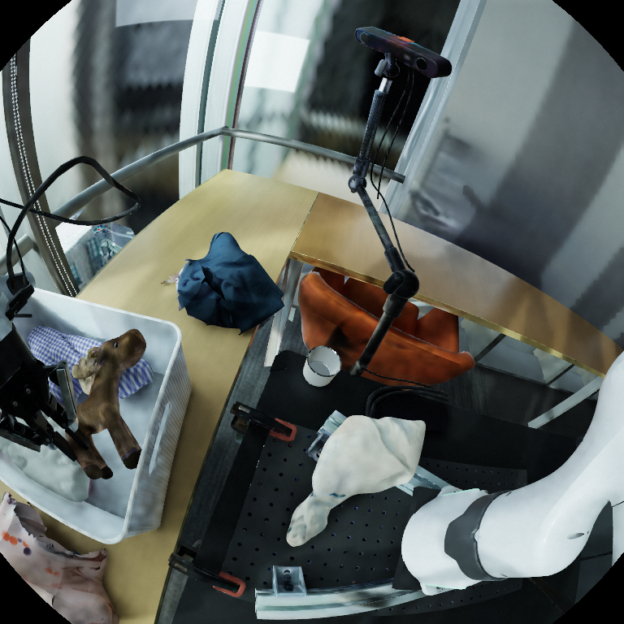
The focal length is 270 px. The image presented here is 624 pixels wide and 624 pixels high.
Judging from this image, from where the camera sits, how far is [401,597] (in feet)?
0.713

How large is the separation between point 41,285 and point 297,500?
2.598ft

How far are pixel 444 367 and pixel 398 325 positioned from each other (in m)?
0.506

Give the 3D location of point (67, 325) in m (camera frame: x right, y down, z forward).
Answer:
(-0.445, 0.024, 0.351)

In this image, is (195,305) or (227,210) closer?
(195,305)

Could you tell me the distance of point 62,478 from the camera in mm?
203

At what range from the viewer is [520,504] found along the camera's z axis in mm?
158

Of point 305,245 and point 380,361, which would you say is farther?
point 305,245

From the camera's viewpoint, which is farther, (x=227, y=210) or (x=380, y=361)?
(x=227, y=210)

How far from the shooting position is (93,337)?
36.8 cm

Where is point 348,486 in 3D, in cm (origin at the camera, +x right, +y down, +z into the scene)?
(5.0, 23.5, 31.1)

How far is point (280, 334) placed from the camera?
1.213 m

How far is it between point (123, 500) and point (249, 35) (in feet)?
5.085

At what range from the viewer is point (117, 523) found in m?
0.213

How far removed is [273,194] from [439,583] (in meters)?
1.179

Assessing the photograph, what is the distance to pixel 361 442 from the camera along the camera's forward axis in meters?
0.329

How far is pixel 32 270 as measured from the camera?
42.5cm
